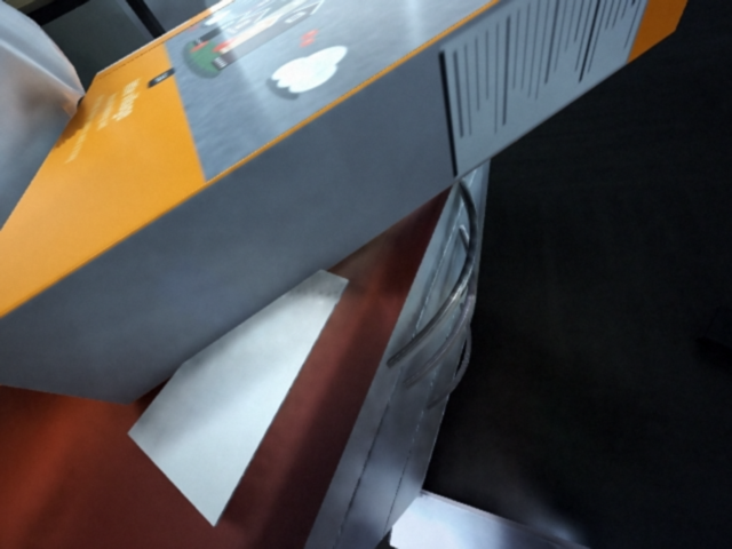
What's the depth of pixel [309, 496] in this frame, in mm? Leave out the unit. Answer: 86
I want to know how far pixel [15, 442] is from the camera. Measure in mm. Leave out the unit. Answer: 100
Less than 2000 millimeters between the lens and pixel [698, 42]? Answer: yes
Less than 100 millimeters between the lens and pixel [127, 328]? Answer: yes
